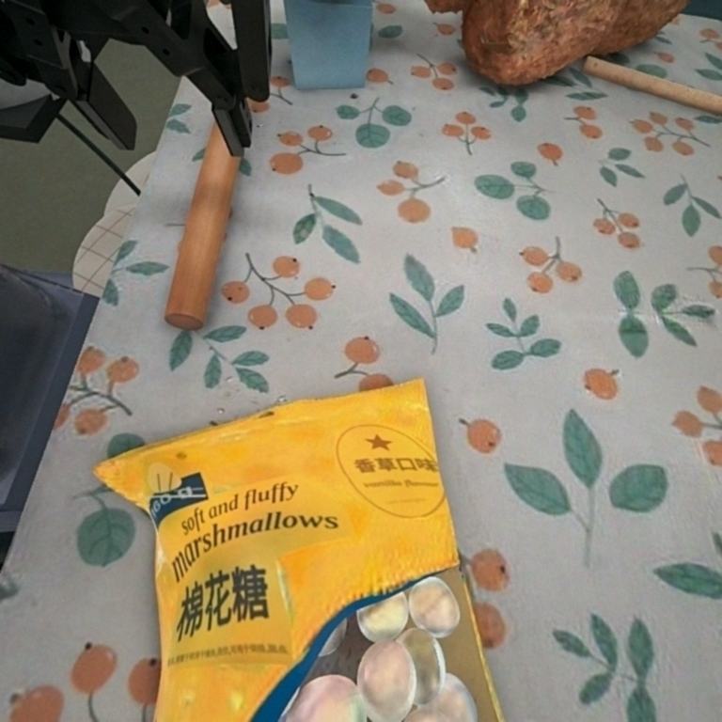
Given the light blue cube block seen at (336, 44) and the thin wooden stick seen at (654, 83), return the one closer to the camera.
The light blue cube block.
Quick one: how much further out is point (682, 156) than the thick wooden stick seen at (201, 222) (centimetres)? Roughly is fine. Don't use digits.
Ten centimetres.
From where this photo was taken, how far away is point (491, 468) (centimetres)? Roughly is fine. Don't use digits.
Twenty-three centimetres.
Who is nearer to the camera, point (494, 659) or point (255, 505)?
Point (255, 505).
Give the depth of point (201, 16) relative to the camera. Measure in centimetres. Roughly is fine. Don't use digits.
Fifteen centimetres.
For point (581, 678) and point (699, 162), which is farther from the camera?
Point (699, 162).
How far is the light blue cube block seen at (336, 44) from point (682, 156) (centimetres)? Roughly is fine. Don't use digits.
Thirty-six centimetres.
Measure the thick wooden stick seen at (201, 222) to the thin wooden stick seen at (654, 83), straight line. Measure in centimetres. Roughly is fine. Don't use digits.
Fifty centimetres.
